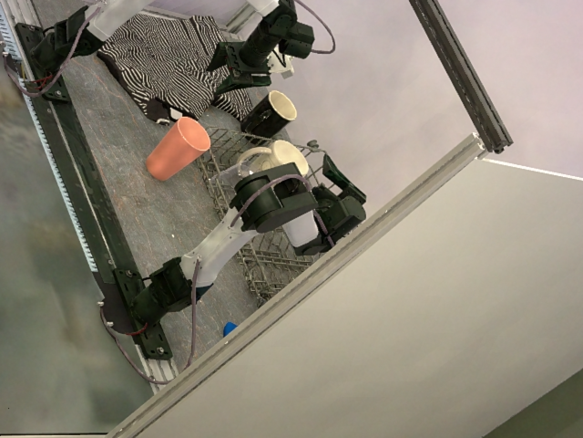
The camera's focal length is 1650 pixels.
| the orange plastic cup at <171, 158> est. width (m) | 0.08 |
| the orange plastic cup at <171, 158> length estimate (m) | 0.15 |
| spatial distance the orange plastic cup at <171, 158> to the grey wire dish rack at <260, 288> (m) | 0.34 |
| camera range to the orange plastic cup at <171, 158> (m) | 3.46 |
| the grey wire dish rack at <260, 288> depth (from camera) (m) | 3.51 |
